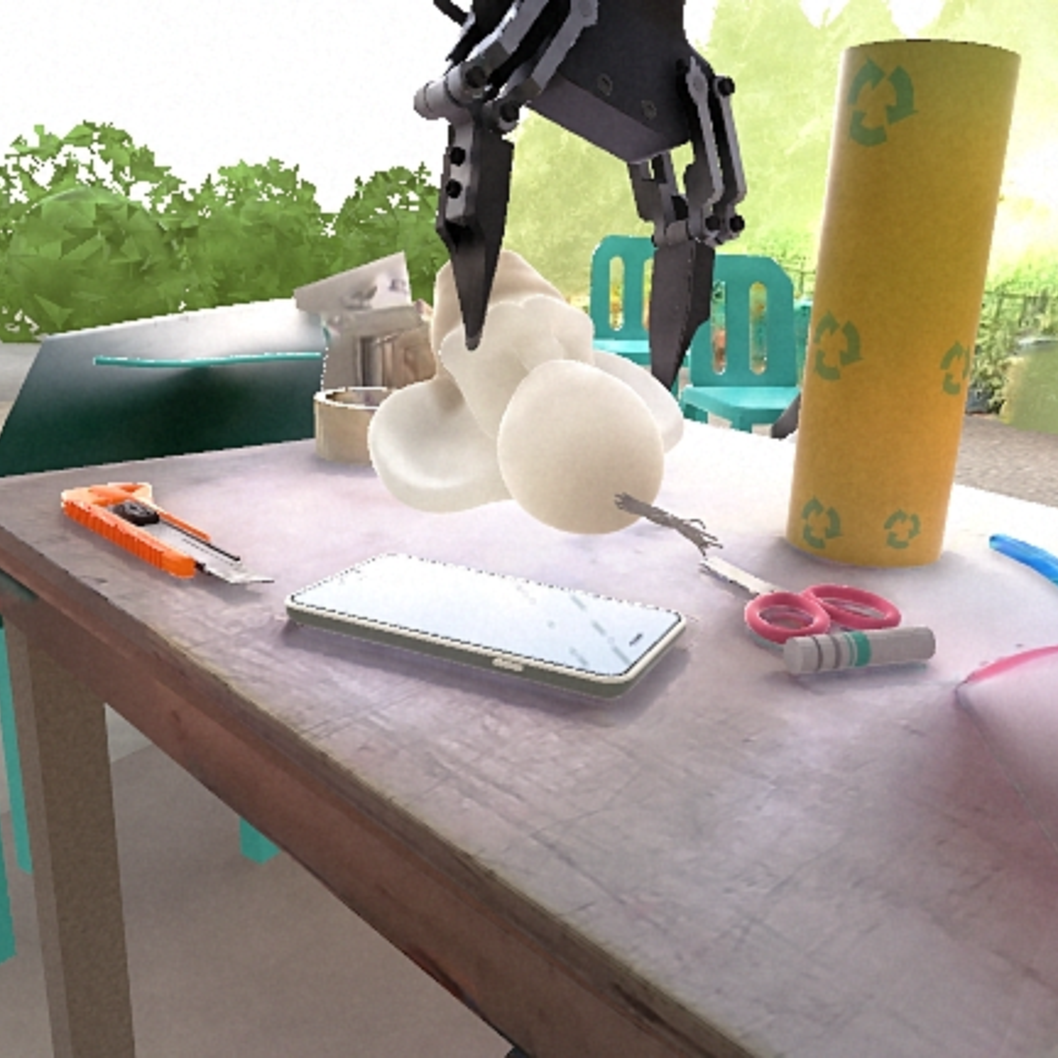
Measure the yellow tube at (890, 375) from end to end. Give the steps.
Actual size ~ 26.6 cm
Endpoints: (867, 565), (933, 39)
Size in pixels = sqrt((933 - 867)**2 + (565 - 39)**2) = 530 px
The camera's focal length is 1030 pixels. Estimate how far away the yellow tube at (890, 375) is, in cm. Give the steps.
Distance = focal length * actual size / size in pixels = 1030 * 26.6 / 530 = 51.7 cm
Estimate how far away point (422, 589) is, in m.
0.454
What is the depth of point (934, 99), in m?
0.500
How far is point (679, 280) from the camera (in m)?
0.358
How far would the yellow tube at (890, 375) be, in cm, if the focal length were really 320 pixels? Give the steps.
Distance = focal length * actual size / size in pixels = 320 * 26.6 / 530 = 16.1 cm
